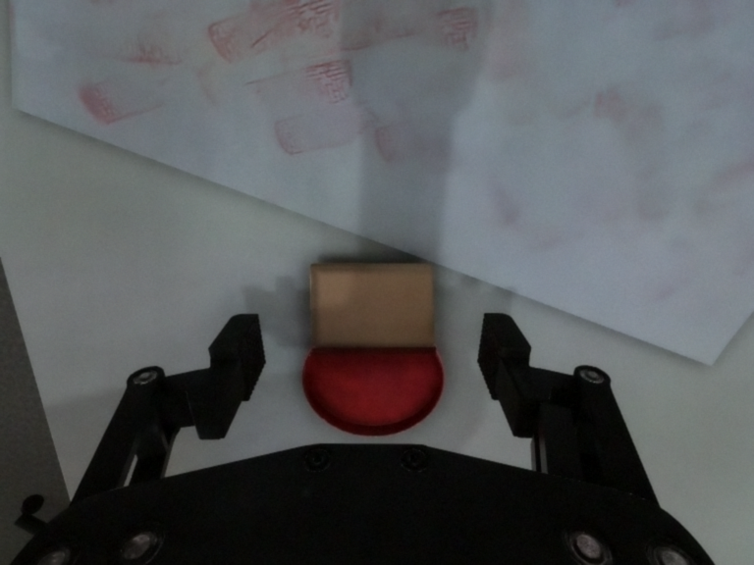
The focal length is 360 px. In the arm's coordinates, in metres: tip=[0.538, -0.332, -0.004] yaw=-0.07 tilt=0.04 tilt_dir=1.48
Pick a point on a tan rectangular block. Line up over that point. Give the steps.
Tan rectangular block: at (379, 319)
Going straight down, the gripper lands at: (372, 310)
Gap right in the picture ≈ 0.002 m
Gap up in the picture ≈ -0.003 m
Picture right, in the arm's axes = (cos(yaw), sin(yaw)) = (cos(-0.07), sin(-0.07)) = (0.998, -0.070)
Picture up, in the arm's axes = (-sin(yaw), cos(yaw)) = (0.070, 0.998)
Move = gap right · picture right + gap up · picture up = 0.002 · (0.998, -0.070) + (-0.003) · (0.070, 0.998) = (0.002, -0.003) m
New position = tip + move = (0.538, -0.332) + (0.002, -0.003) = (0.540, -0.335) m
Length of the move = √(0.002² + (-0.003)²) = 0.004 m
Lined up before moving (within 0.02 m)? 0.004 < 0.02, so yes
